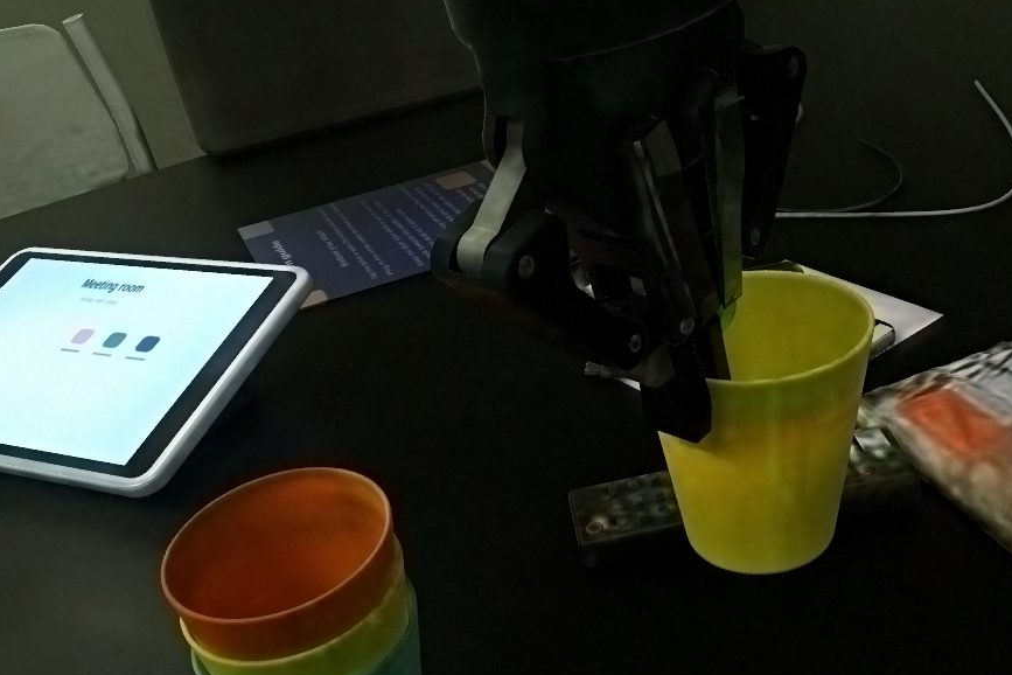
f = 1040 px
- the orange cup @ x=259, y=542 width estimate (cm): 7.7
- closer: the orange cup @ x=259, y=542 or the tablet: orange cup
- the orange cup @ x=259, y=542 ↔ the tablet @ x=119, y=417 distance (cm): 25.9
